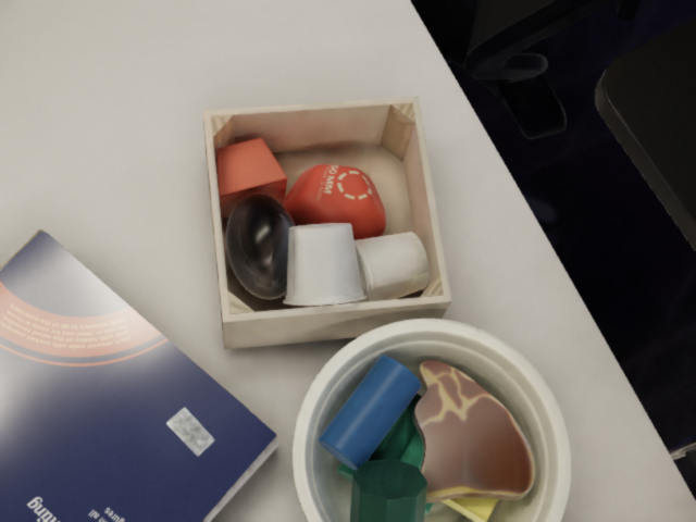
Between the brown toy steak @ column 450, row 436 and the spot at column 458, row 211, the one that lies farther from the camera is the spot at column 458, row 211.
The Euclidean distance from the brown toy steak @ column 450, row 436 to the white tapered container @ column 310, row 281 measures 12 cm.
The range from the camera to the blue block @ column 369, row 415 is 61 cm.
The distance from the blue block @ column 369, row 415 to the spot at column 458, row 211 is 17 cm.
